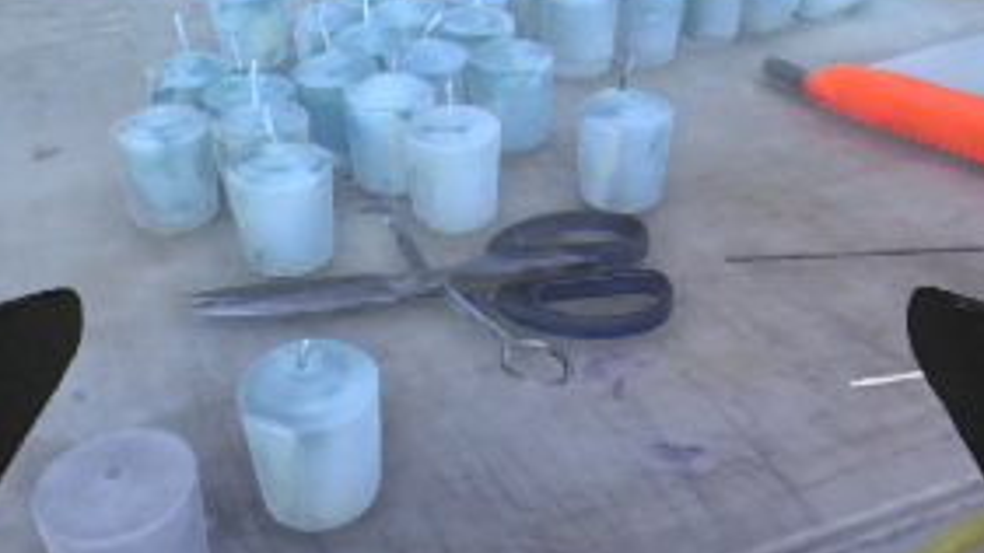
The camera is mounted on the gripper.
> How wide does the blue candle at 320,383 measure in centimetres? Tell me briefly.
About 3.6 cm.
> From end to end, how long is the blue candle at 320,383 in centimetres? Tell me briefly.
around 5.2 cm
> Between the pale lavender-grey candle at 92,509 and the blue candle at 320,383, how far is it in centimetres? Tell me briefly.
Estimated: 6.2 cm.
